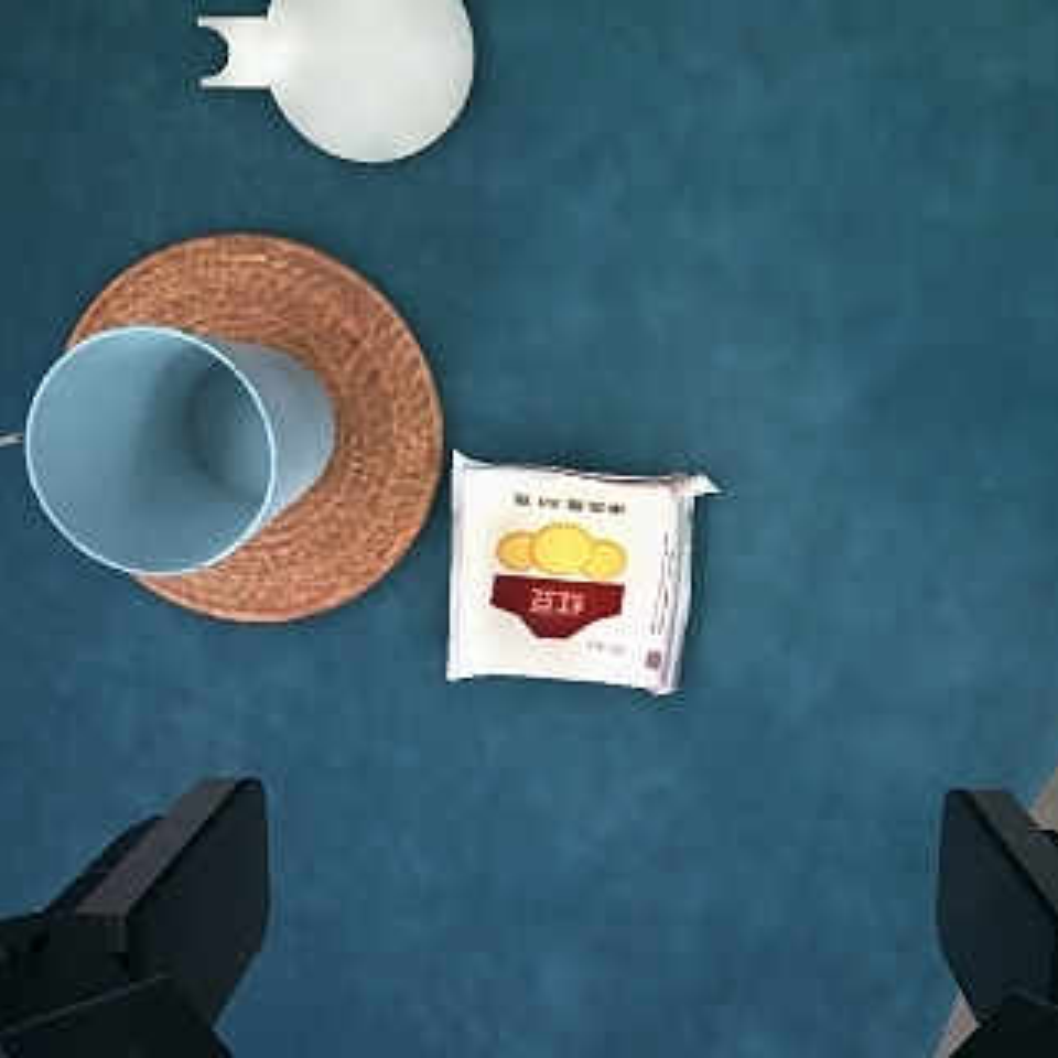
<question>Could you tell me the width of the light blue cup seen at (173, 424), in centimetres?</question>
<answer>9.0 cm</answer>
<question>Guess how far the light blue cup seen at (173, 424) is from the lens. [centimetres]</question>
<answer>44.7 cm</answer>
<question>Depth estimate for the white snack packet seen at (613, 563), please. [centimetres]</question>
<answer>43.9 cm</answer>
